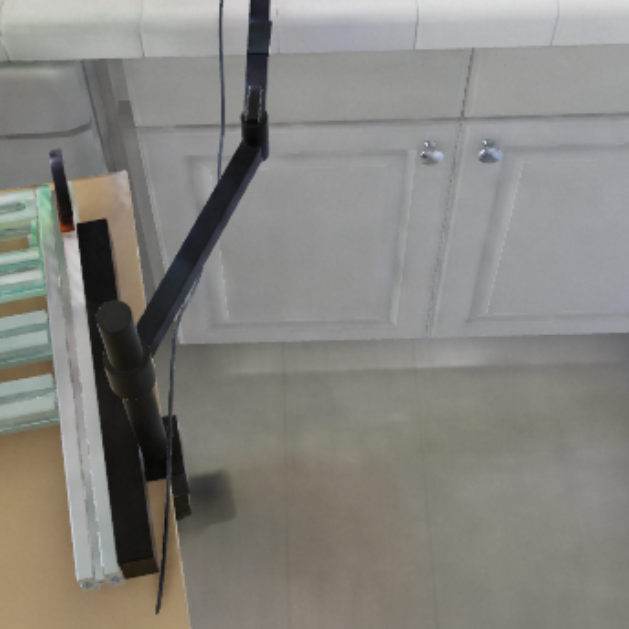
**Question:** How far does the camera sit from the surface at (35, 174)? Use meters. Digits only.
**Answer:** 1.59

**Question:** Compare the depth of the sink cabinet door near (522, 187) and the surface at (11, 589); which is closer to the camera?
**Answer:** surface at (11, 589)

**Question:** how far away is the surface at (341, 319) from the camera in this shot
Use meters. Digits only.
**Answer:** 2.03

